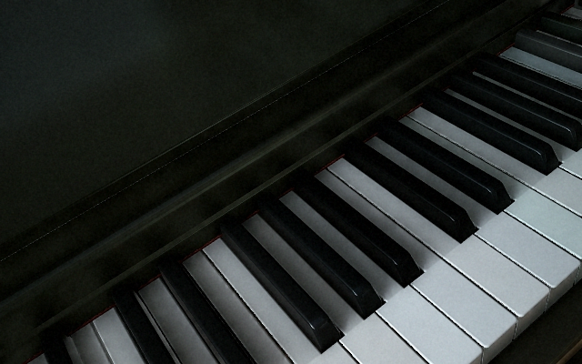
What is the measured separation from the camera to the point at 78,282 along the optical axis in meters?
0.277

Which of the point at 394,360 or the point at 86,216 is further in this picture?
the point at 86,216

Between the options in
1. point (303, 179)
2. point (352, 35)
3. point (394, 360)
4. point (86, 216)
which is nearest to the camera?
point (394, 360)

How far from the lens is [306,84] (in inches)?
12.24

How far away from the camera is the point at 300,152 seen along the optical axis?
1.069 ft

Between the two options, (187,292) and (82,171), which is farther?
(187,292)

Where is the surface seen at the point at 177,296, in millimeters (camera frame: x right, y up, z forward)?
(-61, -61, 287)

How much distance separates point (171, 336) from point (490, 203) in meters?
0.187

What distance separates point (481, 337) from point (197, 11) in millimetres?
213

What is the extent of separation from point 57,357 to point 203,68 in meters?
0.163

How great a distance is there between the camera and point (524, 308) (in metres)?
0.252

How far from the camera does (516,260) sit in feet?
0.891

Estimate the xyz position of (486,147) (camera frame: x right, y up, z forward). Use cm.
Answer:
(12.1, 2.1, 33.1)

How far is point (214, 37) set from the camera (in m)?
0.279

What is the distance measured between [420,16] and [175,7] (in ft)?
0.512

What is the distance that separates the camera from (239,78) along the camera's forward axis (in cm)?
28.1

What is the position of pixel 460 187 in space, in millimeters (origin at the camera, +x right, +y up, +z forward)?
(99, -3, 312)

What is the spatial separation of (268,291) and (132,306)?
72 mm

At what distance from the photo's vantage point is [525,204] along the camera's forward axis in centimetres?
29.5

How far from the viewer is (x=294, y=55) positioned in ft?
0.955

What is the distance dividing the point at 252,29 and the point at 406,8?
0.316 ft

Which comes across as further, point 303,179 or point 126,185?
point 303,179

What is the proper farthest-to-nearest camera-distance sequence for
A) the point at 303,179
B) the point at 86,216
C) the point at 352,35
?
the point at 303,179, the point at 352,35, the point at 86,216
